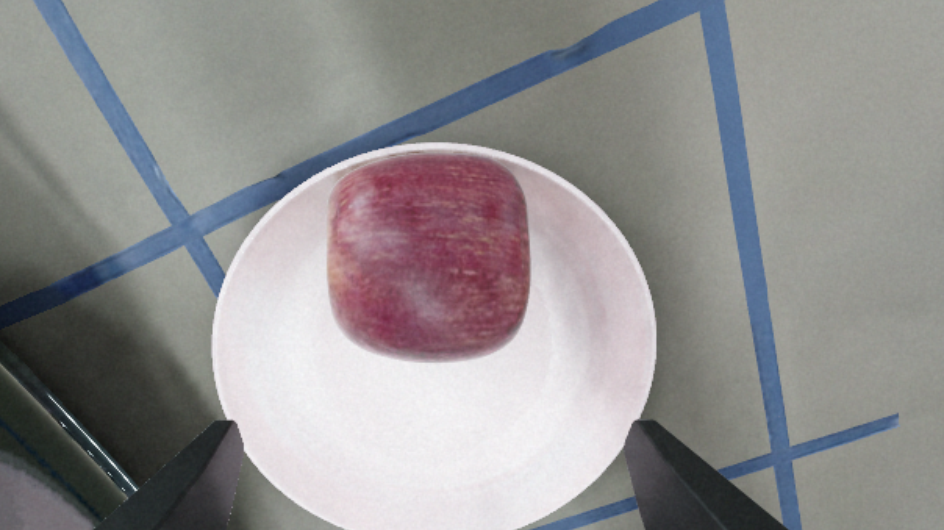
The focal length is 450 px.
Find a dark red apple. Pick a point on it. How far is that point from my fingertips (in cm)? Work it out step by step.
Where the fingertips would meet: pixel (434, 436), depth: about 10.2 cm
Dark red apple: pixel (455, 238), depth: about 13.1 cm
Forward = object depth - fingertip depth = 13.1 - 10.2 = 2.9 cm
Right of the fingertips: about 0.7 cm
Down from the fingertips: about -4.9 cm
Total distance = sqrt(forward^2 + right^2 + down^2) = sqrt(2.9^2 + 0.7^2 + (-4.9)^2) = 5.7 cm
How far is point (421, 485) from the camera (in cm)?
25.0
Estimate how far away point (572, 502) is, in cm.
26.7
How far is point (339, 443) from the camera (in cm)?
24.3
